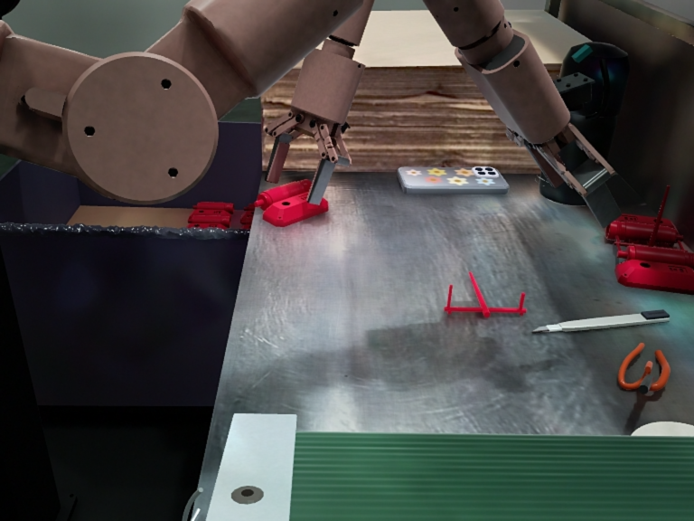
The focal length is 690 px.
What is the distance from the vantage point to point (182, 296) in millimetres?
1119

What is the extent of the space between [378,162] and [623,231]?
0.375 m

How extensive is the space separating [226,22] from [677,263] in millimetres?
646

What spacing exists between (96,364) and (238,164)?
1.931 ft

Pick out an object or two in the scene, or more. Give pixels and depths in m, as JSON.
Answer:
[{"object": "phone", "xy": [449, 181], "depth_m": 1.025}, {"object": "white utility knife", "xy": [614, 321], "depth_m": 0.728}, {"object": "red branching sticks", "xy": [515, 310], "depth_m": 0.736}]

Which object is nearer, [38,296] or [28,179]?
[38,296]

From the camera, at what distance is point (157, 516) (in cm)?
108.2

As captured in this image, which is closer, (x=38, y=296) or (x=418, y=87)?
(x=418, y=87)

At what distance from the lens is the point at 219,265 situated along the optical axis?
1094 millimetres

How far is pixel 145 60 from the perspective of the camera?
0.295m

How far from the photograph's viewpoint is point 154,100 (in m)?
0.298

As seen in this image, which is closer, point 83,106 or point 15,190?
point 83,106

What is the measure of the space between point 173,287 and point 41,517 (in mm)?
384

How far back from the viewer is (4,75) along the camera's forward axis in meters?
0.325

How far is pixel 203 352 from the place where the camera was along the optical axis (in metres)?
1.176

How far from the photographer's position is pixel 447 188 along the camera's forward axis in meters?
1.007

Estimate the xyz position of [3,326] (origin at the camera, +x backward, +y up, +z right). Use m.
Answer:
(-0.857, -0.082, -0.428)

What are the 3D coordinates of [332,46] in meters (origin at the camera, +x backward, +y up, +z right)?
(-0.871, 0.270, -0.019)
